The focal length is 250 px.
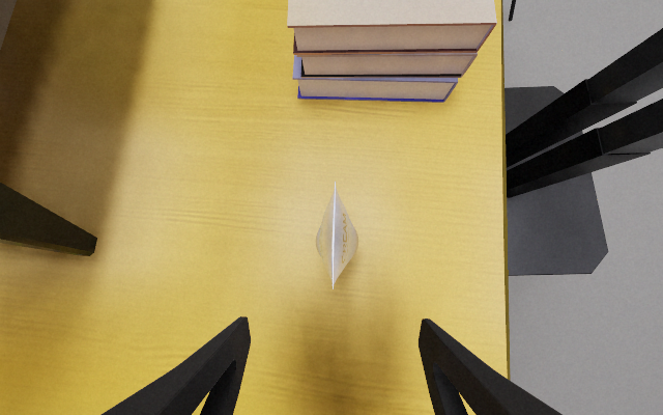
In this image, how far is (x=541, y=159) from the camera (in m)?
0.548

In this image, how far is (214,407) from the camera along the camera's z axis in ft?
0.263

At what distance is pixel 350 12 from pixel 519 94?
90.3 centimetres

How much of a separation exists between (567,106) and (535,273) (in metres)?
0.476

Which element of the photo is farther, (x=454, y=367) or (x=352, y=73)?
(x=352, y=73)

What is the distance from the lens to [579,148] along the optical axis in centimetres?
46.1

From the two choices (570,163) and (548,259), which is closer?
(570,163)

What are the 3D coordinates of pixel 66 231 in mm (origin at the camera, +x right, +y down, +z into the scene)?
(-249, 23, 234)

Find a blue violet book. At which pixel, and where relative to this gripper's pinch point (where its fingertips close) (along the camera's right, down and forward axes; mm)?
[322, 89], offset (-11, -177, 169)

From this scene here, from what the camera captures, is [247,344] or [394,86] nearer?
[247,344]

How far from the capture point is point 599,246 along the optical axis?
0.734m

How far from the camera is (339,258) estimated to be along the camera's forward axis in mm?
135

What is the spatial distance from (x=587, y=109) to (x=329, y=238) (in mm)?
600

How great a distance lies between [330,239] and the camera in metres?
0.132

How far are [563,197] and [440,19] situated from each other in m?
0.853

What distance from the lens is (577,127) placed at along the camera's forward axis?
52.1 centimetres

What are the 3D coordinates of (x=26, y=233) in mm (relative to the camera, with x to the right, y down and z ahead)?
(-252, 22, 206)

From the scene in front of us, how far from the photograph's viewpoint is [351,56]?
222 mm
